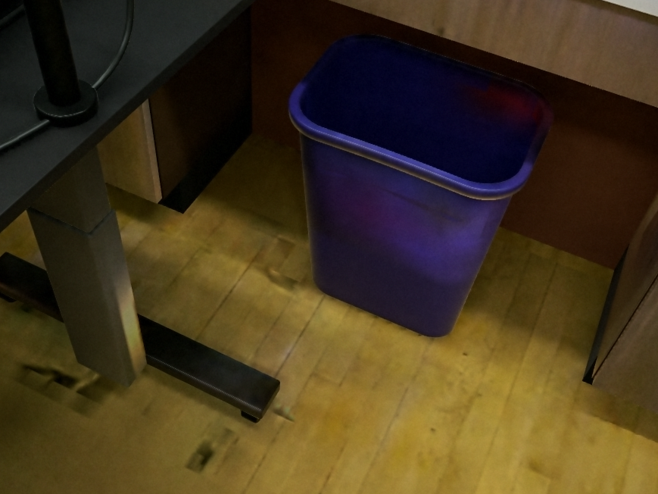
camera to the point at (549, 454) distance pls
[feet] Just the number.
4.5
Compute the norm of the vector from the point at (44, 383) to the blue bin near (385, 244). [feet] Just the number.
2.2
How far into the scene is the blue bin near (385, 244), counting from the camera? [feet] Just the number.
4.4
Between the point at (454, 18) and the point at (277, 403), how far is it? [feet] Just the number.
2.5
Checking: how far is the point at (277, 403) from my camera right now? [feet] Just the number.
4.6
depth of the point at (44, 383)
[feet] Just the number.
4.6
